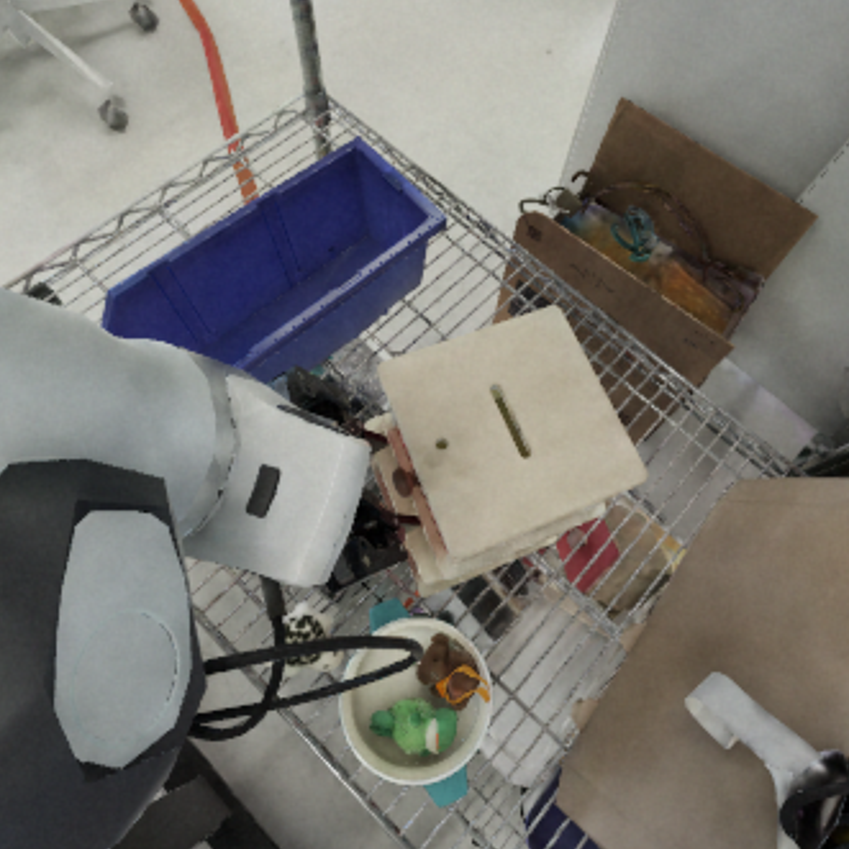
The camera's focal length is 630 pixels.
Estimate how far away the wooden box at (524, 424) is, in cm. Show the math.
True span: about 17.0 cm
Edge pixels: (392, 481), (605, 390)
Span in the image = sqrt((605 - 392)^2 + (481 - 390)^2) = 232 px
Depth = focal length * true span / span in the image = 630 * 17.0 / 232 = 46.2 cm
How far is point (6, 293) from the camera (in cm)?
19.5
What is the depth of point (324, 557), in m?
0.25
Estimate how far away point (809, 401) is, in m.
1.47
